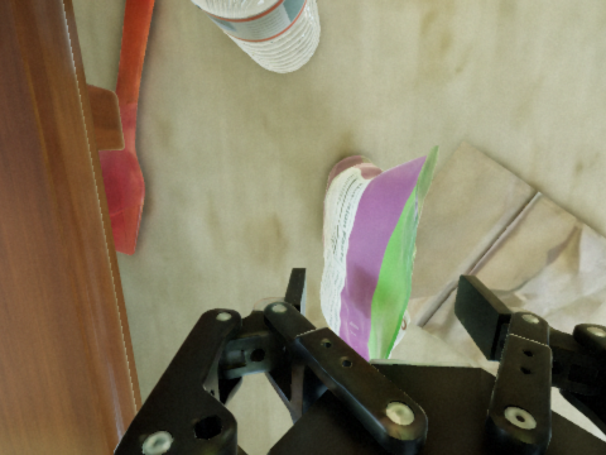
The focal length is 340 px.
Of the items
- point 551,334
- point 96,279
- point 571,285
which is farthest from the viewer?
point 571,285

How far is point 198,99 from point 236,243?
135 mm

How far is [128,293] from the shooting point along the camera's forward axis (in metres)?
0.36

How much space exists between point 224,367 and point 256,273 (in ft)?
0.74

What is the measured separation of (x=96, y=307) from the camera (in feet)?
0.63

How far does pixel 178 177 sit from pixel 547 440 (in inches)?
12.55

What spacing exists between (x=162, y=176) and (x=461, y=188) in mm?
275

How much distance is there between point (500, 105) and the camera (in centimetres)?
27.6

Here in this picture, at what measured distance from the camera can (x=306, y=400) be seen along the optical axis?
0.326 ft

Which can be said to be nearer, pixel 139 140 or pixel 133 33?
pixel 133 33

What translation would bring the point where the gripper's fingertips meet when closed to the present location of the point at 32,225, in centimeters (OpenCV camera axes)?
(-17.6, -2.9, 0.5)

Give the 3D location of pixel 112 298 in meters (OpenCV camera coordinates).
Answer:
(-0.111, 0.042, 0.203)

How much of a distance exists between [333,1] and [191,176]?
19.3cm

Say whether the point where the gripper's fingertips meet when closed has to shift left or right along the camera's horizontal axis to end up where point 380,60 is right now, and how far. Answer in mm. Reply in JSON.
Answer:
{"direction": "right", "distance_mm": 26}

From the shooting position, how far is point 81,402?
202 millimetres

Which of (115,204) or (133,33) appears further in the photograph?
(115,204)

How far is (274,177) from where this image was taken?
31.2cm

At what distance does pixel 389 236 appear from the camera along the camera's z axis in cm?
13.7

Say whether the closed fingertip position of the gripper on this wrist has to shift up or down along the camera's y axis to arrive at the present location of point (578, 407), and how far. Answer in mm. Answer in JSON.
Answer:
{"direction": "down", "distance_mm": 32}

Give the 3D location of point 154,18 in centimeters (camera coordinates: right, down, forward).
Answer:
(-12.5, -17.6, 29.0)

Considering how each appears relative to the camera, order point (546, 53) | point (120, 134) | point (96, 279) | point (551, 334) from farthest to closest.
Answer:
point (546, 53), point (120, 134), point (96, 279), point (551, 334)

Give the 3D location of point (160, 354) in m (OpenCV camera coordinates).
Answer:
(-0.155, 0.139, 0.376)

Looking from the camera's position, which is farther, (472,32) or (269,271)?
(269,271)

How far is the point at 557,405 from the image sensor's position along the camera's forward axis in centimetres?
33.9

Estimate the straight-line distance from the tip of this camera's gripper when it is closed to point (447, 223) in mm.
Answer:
161

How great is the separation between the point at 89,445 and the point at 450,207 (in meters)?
0.31

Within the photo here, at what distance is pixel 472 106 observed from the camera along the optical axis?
278 millimetres
